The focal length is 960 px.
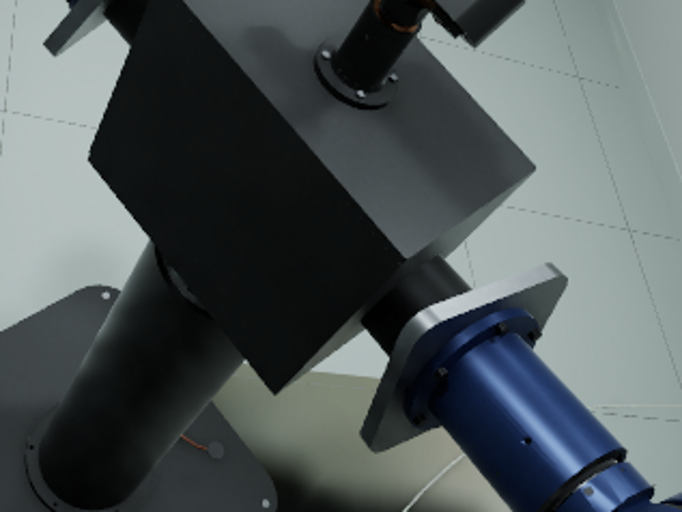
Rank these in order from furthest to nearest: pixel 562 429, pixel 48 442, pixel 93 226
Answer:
pixel 93 226 > pixel 48 442 > pixel 562 429

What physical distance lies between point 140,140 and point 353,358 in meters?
1.432

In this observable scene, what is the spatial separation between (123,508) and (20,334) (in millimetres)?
313

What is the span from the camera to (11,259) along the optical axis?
1946 millimetres

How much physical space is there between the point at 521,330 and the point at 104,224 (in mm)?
1481

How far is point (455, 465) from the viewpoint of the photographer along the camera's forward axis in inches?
85.70

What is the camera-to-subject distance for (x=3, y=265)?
1.929 m

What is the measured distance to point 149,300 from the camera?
95.2 centimetres

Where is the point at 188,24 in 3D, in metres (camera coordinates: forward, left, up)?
(0.723, 0.117, 0.177)

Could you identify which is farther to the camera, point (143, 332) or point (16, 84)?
point (16, 84)

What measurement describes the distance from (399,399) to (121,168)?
331mm

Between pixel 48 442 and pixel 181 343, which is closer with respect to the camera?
pixel 181 343

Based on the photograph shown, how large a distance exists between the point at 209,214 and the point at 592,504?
0.373 m

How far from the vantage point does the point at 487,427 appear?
718 mm

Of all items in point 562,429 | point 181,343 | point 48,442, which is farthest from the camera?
point 48,442

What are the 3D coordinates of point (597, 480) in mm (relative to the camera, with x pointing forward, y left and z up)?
(681, -176, -155)

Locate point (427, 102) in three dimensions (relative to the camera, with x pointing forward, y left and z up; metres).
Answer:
(0.778, -0.069, 0.124)

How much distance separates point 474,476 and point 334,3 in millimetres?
1588

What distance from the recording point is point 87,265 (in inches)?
79.42

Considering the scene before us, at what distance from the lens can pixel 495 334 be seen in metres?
0.748

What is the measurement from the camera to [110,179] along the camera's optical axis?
886mm

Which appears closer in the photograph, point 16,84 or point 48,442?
point 48,442

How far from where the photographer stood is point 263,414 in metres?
2.025
